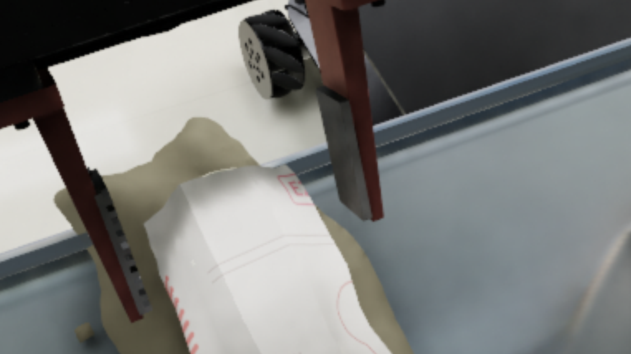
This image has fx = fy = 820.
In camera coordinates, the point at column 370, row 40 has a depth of 119.4 centimeters.
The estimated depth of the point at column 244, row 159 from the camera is 31.2 centimeters.
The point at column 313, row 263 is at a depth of 22.7 centimeters.
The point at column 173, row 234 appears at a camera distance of 23.3 centimeters.
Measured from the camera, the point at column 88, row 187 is 21.6 centimeters away.
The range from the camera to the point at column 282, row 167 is 25.1 centimeters.
